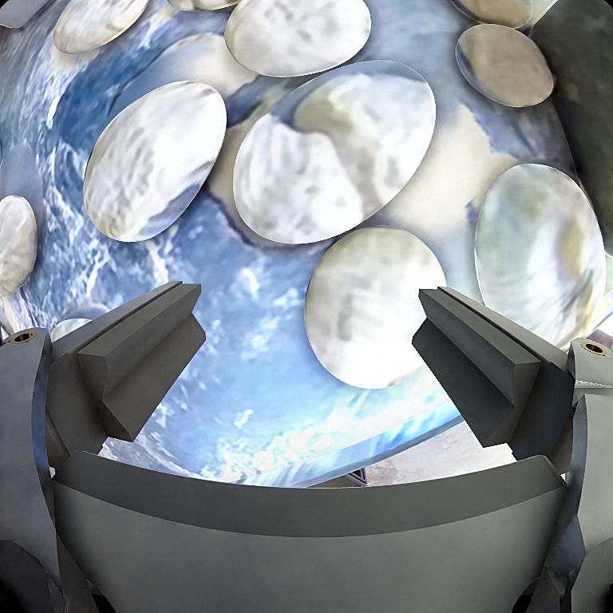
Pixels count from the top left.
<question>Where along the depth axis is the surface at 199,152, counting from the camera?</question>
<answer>127 millimeters</answer>
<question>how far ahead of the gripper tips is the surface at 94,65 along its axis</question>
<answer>61 millimeters</answer>
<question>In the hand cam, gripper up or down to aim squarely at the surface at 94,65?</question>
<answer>up</answer>
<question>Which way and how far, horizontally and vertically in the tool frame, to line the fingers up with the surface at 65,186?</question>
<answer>left: 175 millimeters, up: 70 millimeters</answer>
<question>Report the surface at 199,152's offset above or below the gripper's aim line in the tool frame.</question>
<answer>up: 68 millimeters</answer>
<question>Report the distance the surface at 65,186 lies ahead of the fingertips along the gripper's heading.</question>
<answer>61 millimeters</answer>
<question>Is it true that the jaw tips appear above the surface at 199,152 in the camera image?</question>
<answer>no</answer>
